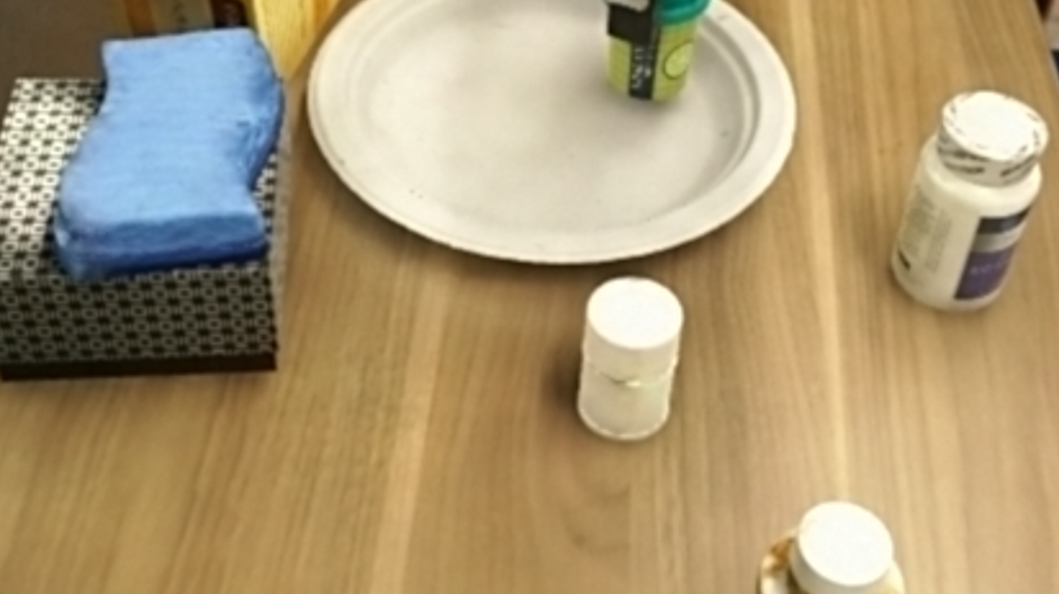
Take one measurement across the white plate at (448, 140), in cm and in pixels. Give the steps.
True span ~ 21.5 cm
Opposite edges: (309, 106), (793, 106)
Span in pixels = 793 - 309 = 484 px
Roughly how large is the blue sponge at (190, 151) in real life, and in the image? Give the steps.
True span ~ 7.7 cm
Opposite edges: (64, 164), (274, 144)
Span in pixels = sqrt((274 - 64)**2 + (164 - 144)**2) = 211 px
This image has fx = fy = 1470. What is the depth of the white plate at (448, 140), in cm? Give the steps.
Depth = focal length * true span / span in pixels = 1470 * 21.5 / 484 = 65.3 cm
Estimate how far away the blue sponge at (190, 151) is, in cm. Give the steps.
Depth = focal length * true span / span in pixels = 1470 * 7.7 / 211 = 53.6 cm
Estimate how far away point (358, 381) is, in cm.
56.1
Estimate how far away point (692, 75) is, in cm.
70.7
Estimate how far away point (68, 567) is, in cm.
49.7
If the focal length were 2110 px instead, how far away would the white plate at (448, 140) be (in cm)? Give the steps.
Depth = focal length * true span / span in pixels = 2110 * 21.5 / 484 = 93.7 cm
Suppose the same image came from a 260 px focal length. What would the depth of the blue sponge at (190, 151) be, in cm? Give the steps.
Depth = focal length * true span / span in pixels = 260 * 7.7 / 211 = 9.5 cm
